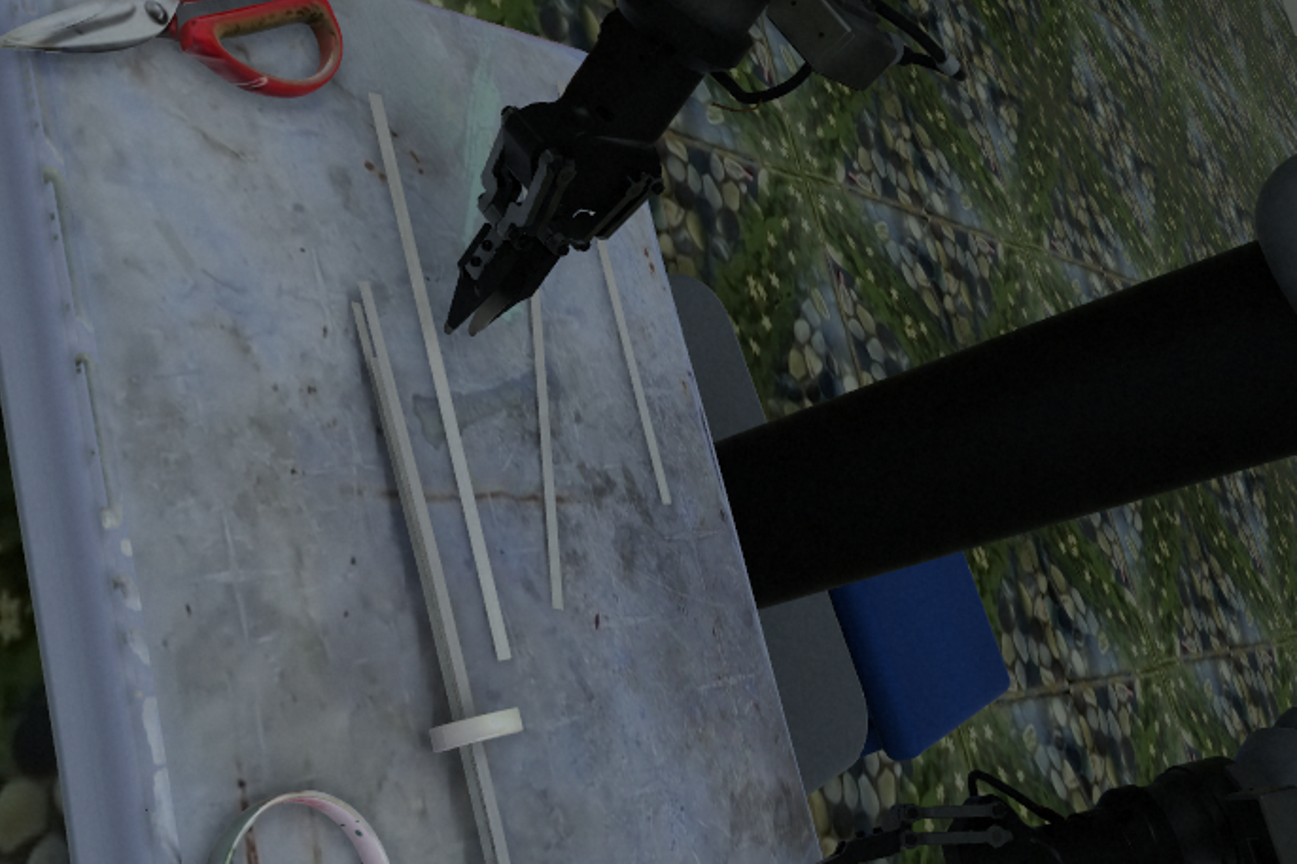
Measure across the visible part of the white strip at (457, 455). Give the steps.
Actual size ≈ 29.8 cm
Edge pixels: (374, 94), (504, 659)
Size in pixels = sqrt((504 - 374)^2 + (659 - 94)^2) = 580 px
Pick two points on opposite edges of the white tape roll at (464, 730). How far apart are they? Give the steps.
Actual size ≈ 4.0 cm
Edge pixels: (431, 740), (520, 718)
Size in pixels = sqrt((520 - 431)^2 + (740 - 718)^2) = 92 px
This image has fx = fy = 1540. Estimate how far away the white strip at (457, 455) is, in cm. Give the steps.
Distance from the camera = focal length * actual size / size in pixels = 1540 * 29.8 / 580 = 79.1 cm
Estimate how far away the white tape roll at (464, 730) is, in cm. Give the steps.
Distance from the camera = focal length * actual size / size in pixels = 1540 * 4.0 / 92 = 67.0 cm
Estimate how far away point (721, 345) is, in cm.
144.6
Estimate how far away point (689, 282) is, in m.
1.444
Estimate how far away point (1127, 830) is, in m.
0.814
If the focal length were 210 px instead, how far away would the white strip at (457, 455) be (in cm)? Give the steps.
Distance from the camera = focal length * actual size / size in pixels = 210 * 29.8 / 580 = 10.8 cm
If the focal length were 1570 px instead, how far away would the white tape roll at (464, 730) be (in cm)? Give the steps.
Distance from the camera = focal length * actual size / size in pixels = 1570 * 4.0 / 92 = 68.3 cm
